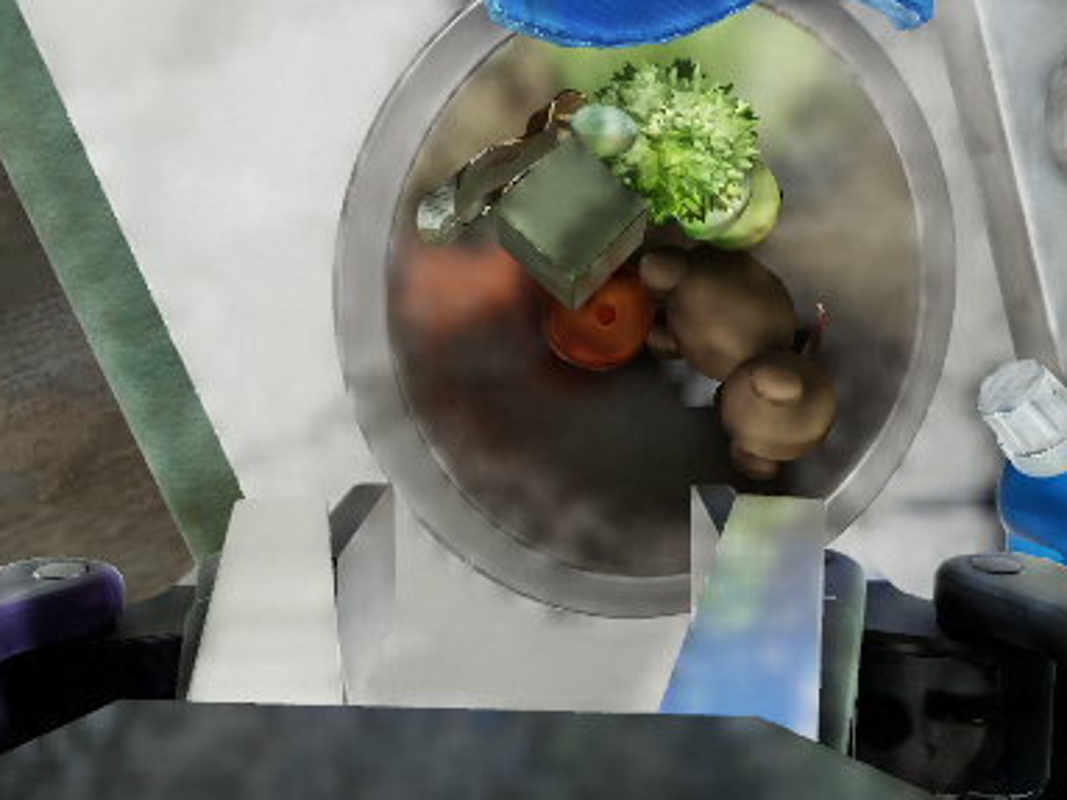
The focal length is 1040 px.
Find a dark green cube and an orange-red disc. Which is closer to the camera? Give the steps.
Dark green cube: at (580, 227), depth ≈ 26.8 cm
Orange-red disc: at (569, 333), depth ≈ 29.6 cm
Compare the depths: 26.8 < 29.6
Answer: dark green cube
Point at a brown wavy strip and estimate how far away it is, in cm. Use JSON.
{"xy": [435, 216], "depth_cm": 26.1}
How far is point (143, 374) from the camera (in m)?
0.61
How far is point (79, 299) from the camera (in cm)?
60.0
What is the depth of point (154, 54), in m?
0.21
